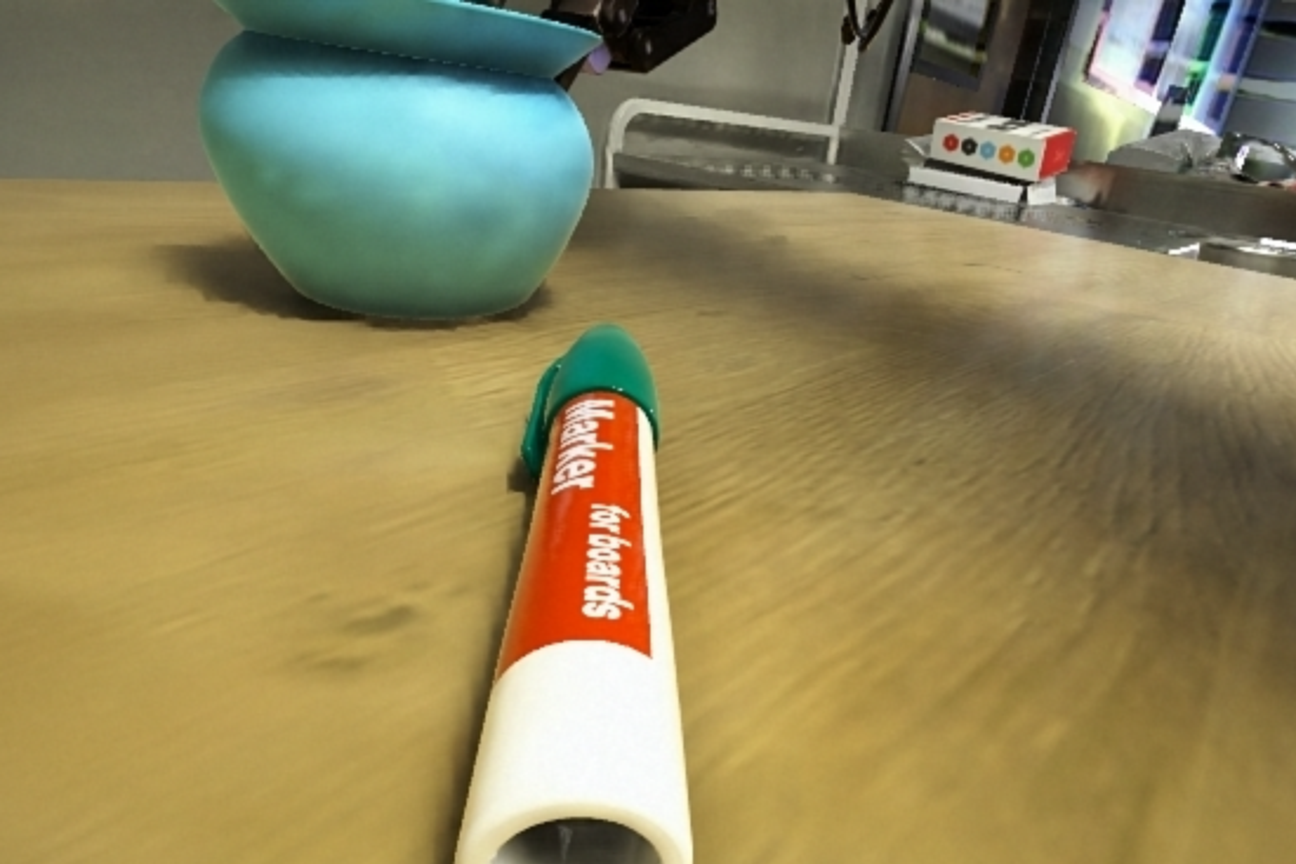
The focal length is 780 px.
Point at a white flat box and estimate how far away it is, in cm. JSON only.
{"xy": [946, 170], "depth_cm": 112.1}
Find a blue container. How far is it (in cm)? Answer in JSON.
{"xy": [340, 114], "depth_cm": 17.2}
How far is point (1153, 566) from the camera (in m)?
0.136
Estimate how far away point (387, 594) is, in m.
0.101
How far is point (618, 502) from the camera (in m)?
0.095
